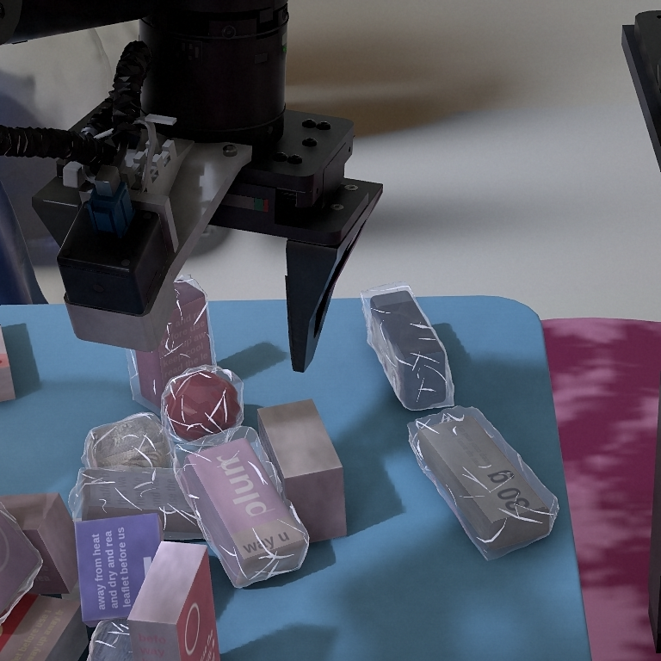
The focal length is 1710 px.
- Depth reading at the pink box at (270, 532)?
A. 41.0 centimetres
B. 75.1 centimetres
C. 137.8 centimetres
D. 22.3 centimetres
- B.
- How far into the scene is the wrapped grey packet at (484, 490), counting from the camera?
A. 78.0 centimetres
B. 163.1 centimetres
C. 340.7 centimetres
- A.
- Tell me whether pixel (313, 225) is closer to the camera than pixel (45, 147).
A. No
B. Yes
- A.
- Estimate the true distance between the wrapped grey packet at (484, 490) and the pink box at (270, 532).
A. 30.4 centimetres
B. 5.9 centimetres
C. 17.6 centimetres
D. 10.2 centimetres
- D.
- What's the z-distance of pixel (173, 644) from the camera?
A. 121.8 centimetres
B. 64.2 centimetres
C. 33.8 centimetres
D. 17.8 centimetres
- B.
